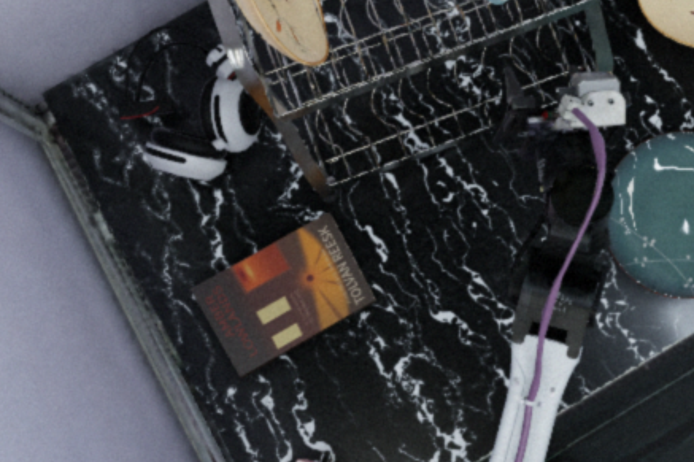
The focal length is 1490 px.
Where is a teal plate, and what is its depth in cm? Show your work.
Pixel: (661, 216)
Endpoints: (690, 130), (690, 298)
Span in the image = 298 − 130 = 168 px
Real span ≈ 21.2 cm
Depth = focal length × real span / span in the image = 1490 × 21.2 / 168 = 188.0 cm
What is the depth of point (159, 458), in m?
1.785
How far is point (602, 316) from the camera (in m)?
1.879
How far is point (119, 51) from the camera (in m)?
1.983
